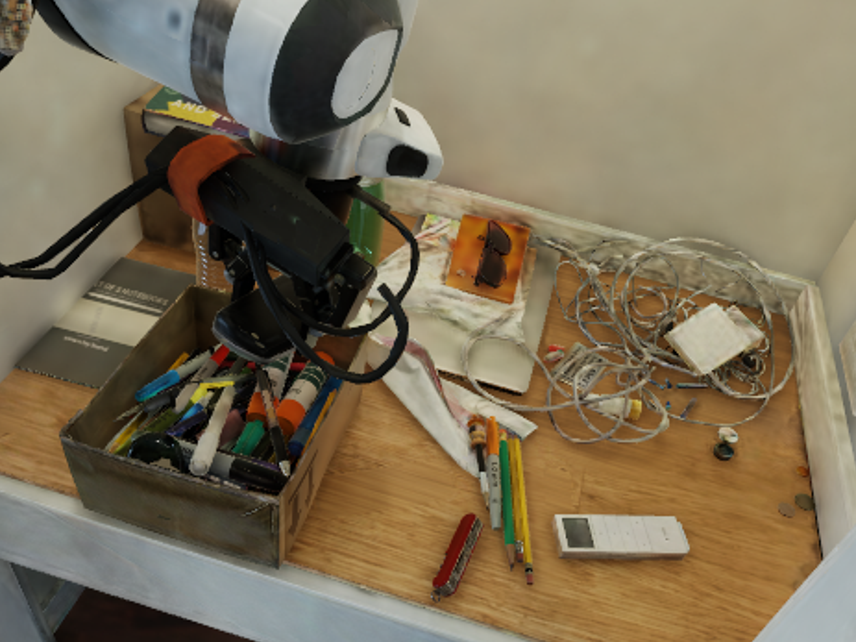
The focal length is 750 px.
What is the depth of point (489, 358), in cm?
91.1
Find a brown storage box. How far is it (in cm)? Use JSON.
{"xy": [130, 480], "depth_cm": 63.8}
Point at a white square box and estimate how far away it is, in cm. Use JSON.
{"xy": [712, 335], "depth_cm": 94.6}
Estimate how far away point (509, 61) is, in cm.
96.2
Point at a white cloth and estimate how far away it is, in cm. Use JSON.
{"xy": [424, 393], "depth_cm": 83.1}
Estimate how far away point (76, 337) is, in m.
0.853
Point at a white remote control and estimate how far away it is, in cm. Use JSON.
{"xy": [570, 537], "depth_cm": 73.6}
